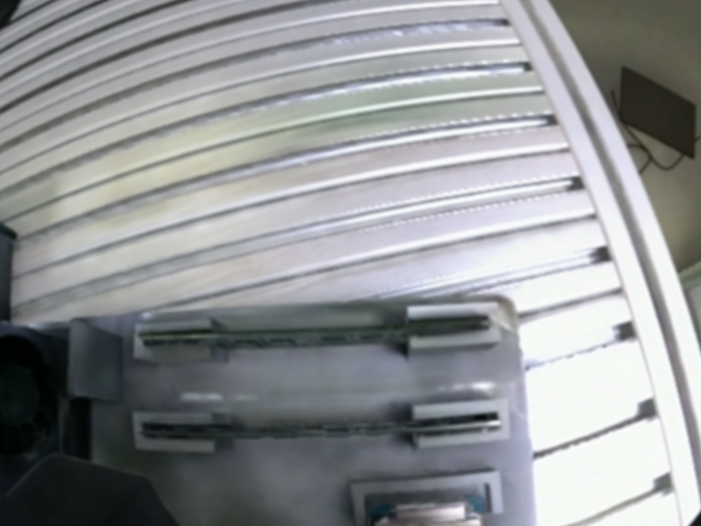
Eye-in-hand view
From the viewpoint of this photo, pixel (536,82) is 23.0cm away.
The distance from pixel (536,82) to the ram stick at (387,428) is 20.3cm.
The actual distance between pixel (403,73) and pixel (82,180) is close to 19.3cm.
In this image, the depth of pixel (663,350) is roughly 17.7cm.
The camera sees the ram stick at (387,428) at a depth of 15.3cm.
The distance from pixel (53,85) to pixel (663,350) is 42.4cm.
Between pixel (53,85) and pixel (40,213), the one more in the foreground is pixel (40,213).
